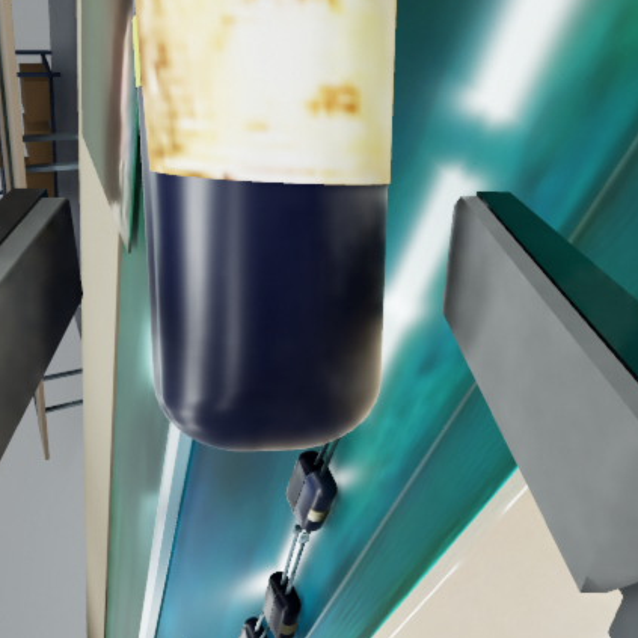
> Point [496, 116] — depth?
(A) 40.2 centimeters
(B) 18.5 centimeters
(A)
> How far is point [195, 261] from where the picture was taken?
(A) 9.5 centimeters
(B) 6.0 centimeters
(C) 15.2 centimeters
(B)
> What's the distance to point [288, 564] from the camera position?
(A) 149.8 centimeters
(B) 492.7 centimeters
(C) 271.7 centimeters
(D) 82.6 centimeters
(D)
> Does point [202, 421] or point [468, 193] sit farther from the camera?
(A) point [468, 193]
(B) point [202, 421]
(A)
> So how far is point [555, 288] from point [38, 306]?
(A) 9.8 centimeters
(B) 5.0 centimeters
(B)
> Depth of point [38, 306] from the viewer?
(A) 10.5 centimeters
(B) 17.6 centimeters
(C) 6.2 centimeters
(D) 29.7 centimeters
(C)
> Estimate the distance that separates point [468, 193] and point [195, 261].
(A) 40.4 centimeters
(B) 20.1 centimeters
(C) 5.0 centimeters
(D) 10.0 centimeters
(A)
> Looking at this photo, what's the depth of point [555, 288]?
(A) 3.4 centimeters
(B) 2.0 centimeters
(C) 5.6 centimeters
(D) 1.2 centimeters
(C)
